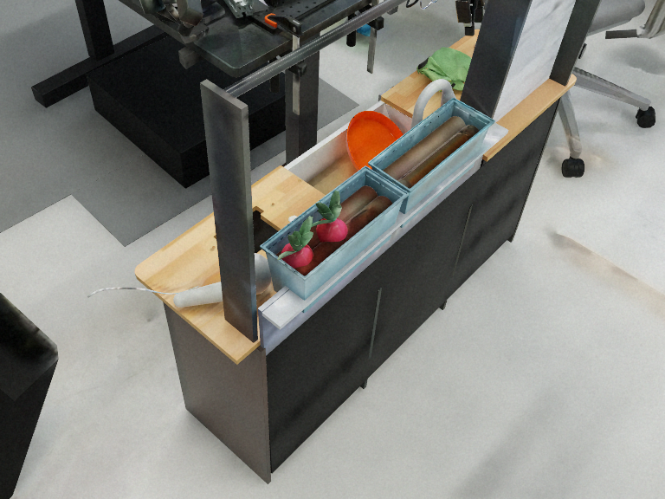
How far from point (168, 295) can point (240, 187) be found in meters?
0.42

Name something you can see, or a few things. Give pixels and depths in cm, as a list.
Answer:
- faucet (442, 83): 140.8 cm
- white vr controller (203, 295): 129.3 cm
- toy radish (326, 232): 122.3 cm

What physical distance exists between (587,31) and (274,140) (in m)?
1.11

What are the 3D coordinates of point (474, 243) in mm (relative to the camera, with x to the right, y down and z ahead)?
(366, -15, 1920)

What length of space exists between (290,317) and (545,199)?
1.40 metres

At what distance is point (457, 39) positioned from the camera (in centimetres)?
288.7

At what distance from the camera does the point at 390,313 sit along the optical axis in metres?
1.70

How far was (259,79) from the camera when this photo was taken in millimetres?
928

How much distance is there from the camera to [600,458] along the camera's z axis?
5.873ft

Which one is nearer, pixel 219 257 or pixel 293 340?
pixel 219 257

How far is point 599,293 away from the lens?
6.944ft

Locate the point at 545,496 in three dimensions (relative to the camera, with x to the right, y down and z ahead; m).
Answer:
(0.493, 0.573, 1.722)

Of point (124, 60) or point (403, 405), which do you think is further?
point (124, 60)

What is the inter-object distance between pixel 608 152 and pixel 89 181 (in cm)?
169.6

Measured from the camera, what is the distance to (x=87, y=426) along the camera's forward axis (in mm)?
1774

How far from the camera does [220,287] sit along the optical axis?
1294mm

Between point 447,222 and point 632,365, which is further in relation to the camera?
point 632,365

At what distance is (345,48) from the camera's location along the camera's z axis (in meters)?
2.81
